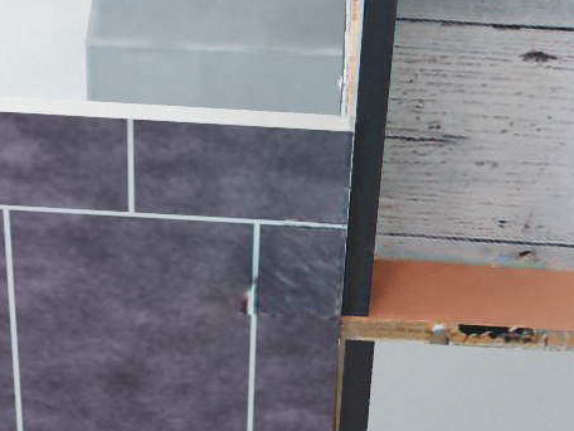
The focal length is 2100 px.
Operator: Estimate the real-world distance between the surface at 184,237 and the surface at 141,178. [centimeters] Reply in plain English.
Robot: About 3.3cm, straight-line.
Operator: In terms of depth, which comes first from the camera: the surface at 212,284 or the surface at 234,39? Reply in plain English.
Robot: The surface at 212,284 is closest.
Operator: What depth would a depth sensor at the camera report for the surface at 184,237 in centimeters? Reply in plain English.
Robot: The depth is 81.9cm.
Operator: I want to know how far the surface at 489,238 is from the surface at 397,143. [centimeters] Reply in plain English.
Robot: Looks like 6.2cm.
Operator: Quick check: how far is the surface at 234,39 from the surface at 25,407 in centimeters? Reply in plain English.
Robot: 52.0cm or so.
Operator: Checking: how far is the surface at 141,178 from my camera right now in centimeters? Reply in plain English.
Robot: The surface at 141,178 sits about 80.1cm away.
